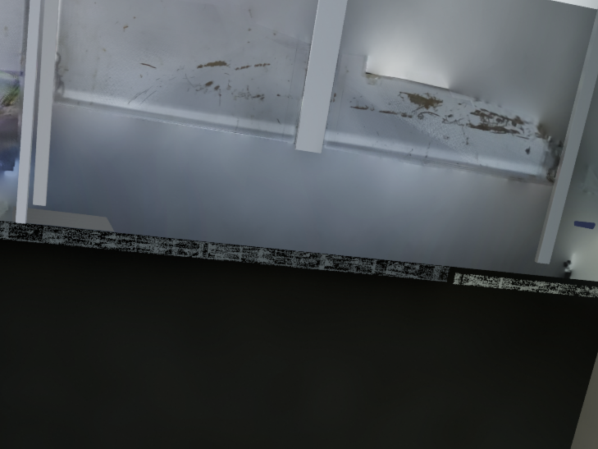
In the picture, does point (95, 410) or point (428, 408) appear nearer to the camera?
point (95, 410)

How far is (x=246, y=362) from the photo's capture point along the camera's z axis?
1.23 meters

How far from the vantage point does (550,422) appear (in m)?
1.44

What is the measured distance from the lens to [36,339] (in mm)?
1121

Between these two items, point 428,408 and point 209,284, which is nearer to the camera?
point 209,284

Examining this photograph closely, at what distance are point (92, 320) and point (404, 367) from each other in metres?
0.67

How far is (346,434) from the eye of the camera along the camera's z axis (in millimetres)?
1328

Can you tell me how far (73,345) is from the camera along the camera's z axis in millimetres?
1141

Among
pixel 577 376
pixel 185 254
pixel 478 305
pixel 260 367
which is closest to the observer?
pixel 185 254

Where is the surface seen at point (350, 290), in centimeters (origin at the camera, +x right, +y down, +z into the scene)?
(10.7, 13.7, 124.7)

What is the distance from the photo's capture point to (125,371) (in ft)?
3.86

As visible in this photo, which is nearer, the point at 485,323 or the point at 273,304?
the point at 273,304

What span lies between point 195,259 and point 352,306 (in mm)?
347

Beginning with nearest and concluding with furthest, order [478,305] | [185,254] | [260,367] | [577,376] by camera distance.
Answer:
[185,254], [260,367], [478,305], [577,376]

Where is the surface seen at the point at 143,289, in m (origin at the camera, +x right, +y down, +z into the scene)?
(-0.305, 0.128, 1.146)

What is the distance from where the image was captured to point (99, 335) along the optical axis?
3.766 ft

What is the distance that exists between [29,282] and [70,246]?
0.10m

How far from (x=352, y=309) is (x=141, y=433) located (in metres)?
0.51

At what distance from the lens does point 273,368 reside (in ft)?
4.10

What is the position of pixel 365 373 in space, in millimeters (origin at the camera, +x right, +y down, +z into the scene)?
(143, 325, 1302)

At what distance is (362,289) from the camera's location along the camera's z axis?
49.31 inches

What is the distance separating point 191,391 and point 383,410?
431 mm

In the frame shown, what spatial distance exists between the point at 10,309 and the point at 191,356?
0.36m
